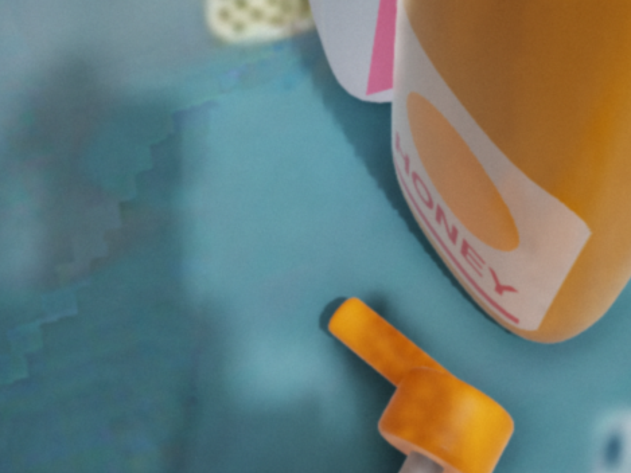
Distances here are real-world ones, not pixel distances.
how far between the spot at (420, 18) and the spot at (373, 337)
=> approx 98 mm
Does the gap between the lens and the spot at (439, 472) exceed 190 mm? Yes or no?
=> yes
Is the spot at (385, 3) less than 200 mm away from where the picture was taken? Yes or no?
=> no
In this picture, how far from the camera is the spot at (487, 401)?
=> I'd say 260 mm.
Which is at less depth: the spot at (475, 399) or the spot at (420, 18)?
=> It looks like the spot at (420, 18) is nearer.
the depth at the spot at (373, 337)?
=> Roughly 277 mm from the viewpoint.
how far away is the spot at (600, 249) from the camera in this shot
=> 216 mm from the camera.
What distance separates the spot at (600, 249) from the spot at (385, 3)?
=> Best guess: 90 mm.
